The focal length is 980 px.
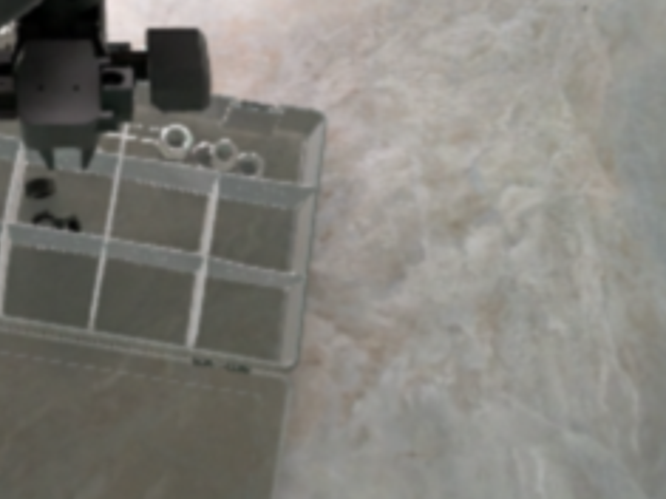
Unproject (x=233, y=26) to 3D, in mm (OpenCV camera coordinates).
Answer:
(-82, -184, 803)

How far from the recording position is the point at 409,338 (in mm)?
784

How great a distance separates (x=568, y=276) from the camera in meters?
0.827

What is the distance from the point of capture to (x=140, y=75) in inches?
24.23

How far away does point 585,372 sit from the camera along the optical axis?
81.3cm

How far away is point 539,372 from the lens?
0.804 m

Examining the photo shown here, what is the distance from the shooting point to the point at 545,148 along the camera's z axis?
84.6 cm

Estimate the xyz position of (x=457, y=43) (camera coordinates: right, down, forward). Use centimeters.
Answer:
(10.2, -17.3, 84.8)

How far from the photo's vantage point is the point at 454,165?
82.4cm

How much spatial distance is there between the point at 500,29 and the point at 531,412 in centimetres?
31.5

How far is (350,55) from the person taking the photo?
0.822 metres

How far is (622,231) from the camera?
0.846 meters

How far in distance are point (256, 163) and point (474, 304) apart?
20.2cm

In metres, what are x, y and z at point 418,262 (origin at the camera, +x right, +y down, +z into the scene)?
(0.063, 0.009, 0.799)
